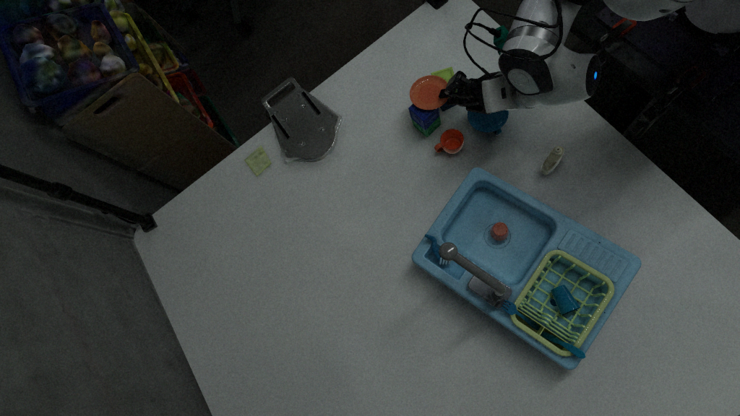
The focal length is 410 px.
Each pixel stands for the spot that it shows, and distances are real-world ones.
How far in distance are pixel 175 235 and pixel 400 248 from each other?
66.2 cm

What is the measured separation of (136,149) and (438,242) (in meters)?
1.142

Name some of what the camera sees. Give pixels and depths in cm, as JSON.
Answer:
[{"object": "grey mounting plate", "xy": [301, 131], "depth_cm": 115.9}, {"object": "green dish rack", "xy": [598, 311], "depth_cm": 79.5}, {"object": "blue cup", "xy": [564, 299], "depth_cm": 83.8}, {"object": "blue toy sink", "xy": [549, 227], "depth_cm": 91.5}, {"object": "grey toy faucet", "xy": [501, 291], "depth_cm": 72.1}, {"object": "yellow sticky note", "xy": [259, 164], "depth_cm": 118.4}]

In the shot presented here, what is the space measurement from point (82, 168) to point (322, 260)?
83.7 cm

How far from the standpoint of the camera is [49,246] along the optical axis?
92.4 cm

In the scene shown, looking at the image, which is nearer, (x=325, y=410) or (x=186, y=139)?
(x=325, y=410)

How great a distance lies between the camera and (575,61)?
0.676 m

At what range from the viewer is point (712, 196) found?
58.36 inches

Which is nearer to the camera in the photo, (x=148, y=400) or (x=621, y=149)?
(x=148, y=400)

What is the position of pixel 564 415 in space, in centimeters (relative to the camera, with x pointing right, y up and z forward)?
(40.6, -43.5, 85.5)

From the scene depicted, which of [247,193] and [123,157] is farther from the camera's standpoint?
[123,157]

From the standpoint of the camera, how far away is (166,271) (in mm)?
1164

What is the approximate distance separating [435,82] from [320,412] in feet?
2.765

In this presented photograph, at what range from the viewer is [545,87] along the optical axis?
702mm

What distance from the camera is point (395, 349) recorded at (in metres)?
0.966

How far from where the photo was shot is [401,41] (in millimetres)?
1186

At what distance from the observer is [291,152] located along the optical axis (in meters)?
1.148

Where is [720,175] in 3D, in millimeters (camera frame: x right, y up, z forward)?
(1281, 118, 1494)
